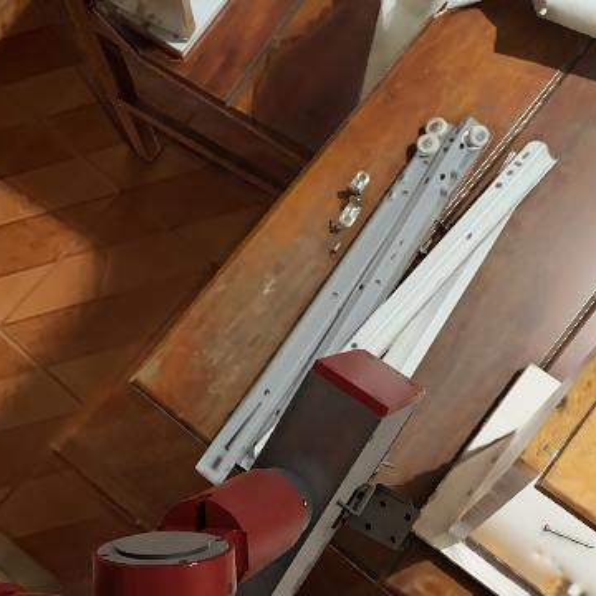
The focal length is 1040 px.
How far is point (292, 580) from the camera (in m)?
0.566
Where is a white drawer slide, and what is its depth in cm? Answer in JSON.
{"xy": [504, 191], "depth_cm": 83.8}
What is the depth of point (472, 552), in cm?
78.0
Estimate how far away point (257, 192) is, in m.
1.726
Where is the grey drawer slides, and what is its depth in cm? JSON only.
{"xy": [426, 219], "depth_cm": 85.5}
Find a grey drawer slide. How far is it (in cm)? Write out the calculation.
Location: (229, 441)
Endpoints: (207, 479), (447, 122)
Apparent span = sqrt((447 - 207)**2 + (479 - 122)**2) = 430 px
Actual span ~ 35.8 cm
Distance from the camera = focal length * actual span / apparent span = 1040 * 35.8 / 430 = 86.6 cm
